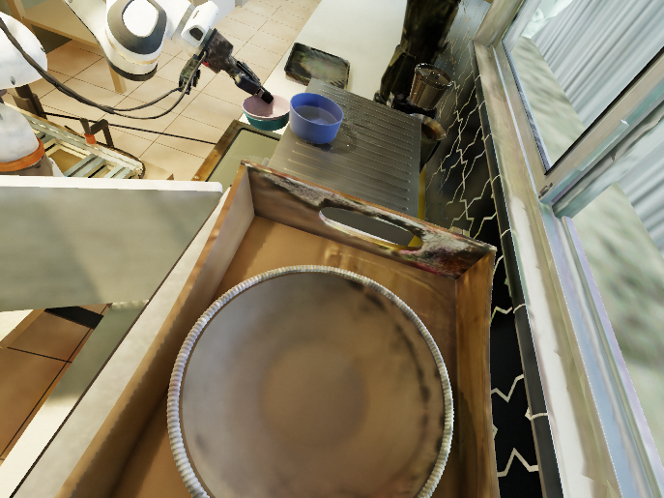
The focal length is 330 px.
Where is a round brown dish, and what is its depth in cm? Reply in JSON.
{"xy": [269, 395], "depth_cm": 32.1}
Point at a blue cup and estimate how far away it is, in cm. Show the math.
Position in the image: (321, 121)
Edges: (290, 110), (339, 126)
Size in the image = √((339 − 290)² + (126 − 110)²) = 52 px
Real size ≈ 9.9 cm
Distance from the camera = focal length × real size ÷ size in the image = 330 × 9.9 ÷ 52 = 62.8 cm
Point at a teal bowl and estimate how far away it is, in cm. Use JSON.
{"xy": [269, 124], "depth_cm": 78.9}
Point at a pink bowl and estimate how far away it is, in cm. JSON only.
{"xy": [263, 109], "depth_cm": 85.3}
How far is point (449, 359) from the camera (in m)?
0.416
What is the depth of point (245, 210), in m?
0.423
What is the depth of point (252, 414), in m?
0.304
